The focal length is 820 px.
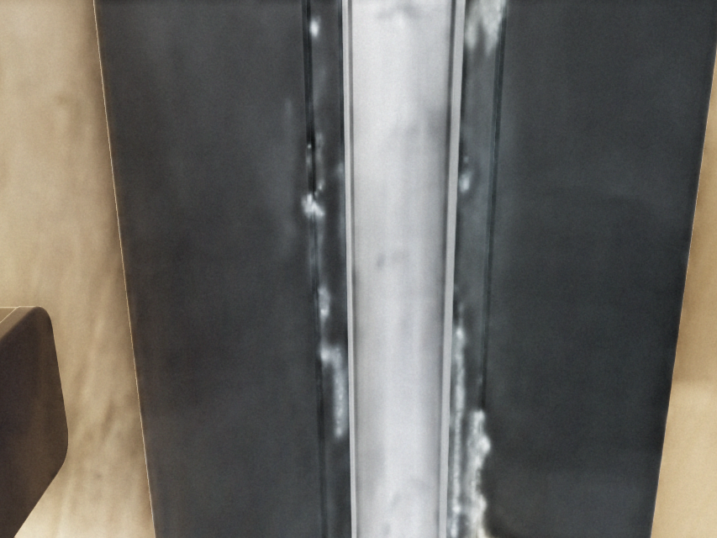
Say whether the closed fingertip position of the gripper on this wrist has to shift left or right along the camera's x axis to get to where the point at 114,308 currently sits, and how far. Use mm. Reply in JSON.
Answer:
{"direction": "left", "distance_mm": 41}

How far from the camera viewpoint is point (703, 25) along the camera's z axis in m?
0.087

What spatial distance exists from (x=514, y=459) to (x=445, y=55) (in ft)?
0.172

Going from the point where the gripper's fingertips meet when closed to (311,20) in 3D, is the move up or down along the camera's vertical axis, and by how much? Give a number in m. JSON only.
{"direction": "up", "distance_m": 0.038}

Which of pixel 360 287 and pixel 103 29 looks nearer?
pixel 103 29

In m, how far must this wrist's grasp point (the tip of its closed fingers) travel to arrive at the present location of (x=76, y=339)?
0.048

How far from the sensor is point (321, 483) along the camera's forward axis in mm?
110

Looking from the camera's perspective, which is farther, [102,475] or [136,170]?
[102,475]

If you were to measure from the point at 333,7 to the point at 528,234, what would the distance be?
3.4cm

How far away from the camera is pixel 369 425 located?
0.121 metres

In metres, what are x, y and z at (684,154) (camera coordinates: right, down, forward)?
(0.037, -0.013, 0.092)

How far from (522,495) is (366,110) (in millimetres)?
54

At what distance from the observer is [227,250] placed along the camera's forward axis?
9.9 centimetres

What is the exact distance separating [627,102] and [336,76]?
0.032 metres

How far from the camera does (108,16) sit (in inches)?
3.58

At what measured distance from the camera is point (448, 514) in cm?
11.1

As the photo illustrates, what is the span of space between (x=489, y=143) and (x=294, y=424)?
0.044m

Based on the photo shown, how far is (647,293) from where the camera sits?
0.321ft

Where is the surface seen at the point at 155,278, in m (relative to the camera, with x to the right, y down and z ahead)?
(-0.025, 0.001, 0.102)

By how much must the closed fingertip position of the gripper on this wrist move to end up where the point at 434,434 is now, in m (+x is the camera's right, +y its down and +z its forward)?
(0.006, 0.013, 0.005)

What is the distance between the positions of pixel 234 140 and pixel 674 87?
0.049m

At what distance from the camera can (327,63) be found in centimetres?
9.1

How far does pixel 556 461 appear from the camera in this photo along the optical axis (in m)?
0.107

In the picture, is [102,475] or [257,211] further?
[102,475]

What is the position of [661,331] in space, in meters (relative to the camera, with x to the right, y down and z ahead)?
(0.037, 0.008, 0.100)
